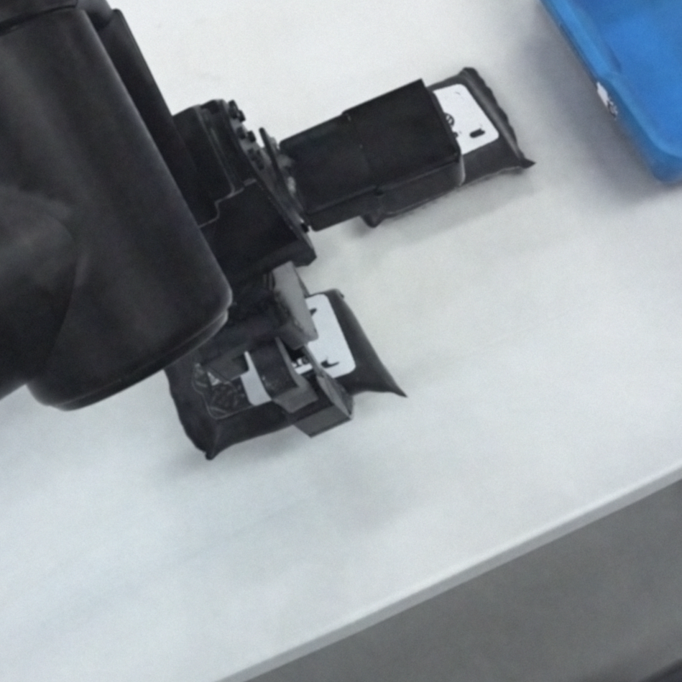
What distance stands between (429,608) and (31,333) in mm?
1147

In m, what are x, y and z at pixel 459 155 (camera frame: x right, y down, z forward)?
(0.051, -0.080, 0.497)

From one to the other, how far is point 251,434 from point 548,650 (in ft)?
2.844

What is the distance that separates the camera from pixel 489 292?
759mm

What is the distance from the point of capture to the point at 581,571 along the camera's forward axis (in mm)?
1438

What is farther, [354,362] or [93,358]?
[354,362]

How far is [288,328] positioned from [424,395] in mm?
211

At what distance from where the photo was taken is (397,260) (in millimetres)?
771

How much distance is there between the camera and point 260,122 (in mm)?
818

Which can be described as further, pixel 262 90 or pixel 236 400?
pixel 262 90

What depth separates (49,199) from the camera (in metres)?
0.344

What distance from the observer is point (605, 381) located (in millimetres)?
732

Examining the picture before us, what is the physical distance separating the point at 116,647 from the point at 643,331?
15.08 inches

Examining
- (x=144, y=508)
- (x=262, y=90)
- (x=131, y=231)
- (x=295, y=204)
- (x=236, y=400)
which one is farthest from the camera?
(x=262, y=90)

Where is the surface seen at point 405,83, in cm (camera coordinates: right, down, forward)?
(4.6, -18.5, 82.8)

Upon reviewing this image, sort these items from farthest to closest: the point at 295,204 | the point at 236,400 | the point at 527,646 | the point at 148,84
the point at 527,646
the point at 236,400
the point at 295,204
the point at 148,84

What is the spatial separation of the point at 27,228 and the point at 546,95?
1.816 ft

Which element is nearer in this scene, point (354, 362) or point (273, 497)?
point (354, 362)

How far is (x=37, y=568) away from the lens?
694 mm

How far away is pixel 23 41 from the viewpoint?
13.35 inches

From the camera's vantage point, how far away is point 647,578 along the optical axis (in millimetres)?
1433

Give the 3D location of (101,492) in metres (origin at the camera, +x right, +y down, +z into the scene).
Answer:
(-0.148, 0.094, 0.712)

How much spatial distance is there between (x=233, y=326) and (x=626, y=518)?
104.2 centimetres
